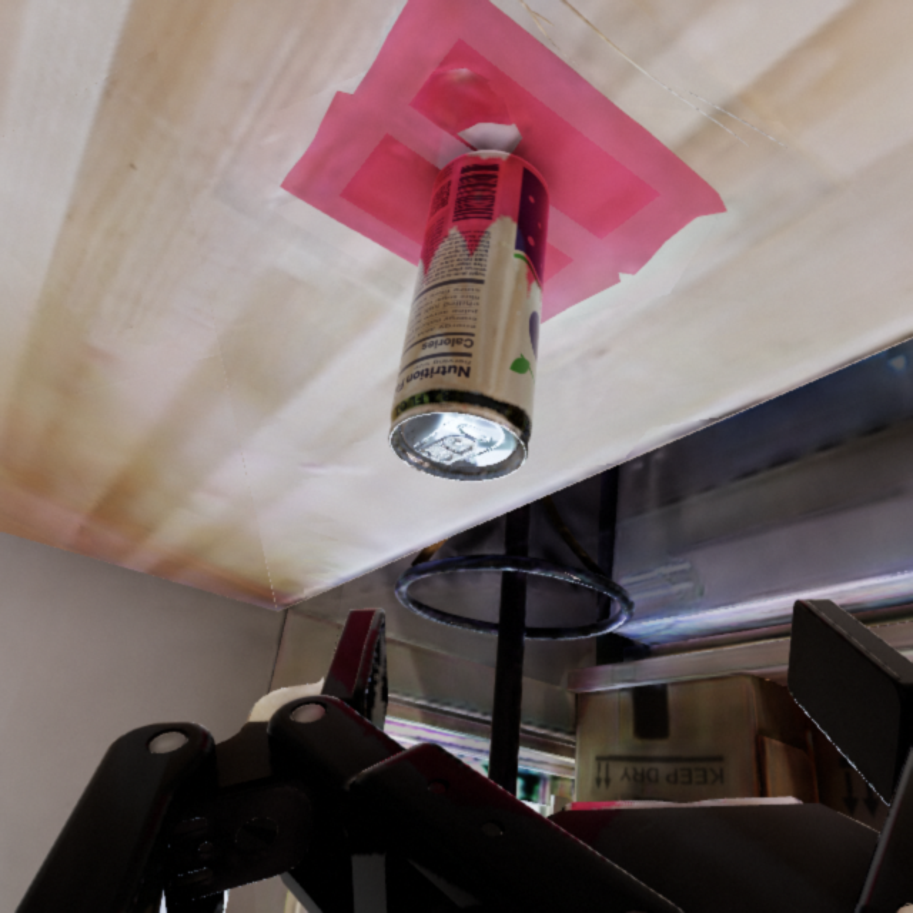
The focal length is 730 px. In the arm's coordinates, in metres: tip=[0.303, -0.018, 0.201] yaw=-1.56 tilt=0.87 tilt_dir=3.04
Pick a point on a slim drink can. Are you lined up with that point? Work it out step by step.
Slim drink can: pixel (477, 334)
Going straight down, the gripper lands at: (601, 43)
Error right in the image ≈ -0.033 m
Error up in the image ≈ -0.044 m
Image right, in the arm's axes = (cos(yaw), sin(yaw)) = (cos(-1.56), sin(-1.56)) = (0.011, -1.000)
Image up, in the arm's axes = (-sin(yaw), cos(yaw)) = (1.000, 0.011)
Move = error right * image right + error up * image up = -0.033 * (0.011, -1.000) + (-0.044) * (1.000, 0.011) = (-0.044, 0.033) m
Target = tip + move = (0.303, -0.018) + (-0.044, 0.033) = (0.259, 0.015) m
Length of the move = sqrt((-0.044)^2 + 0.033^2) = 0.055 m
Lined up (within 0.02 m)? 0.055 >= 0.02, so no
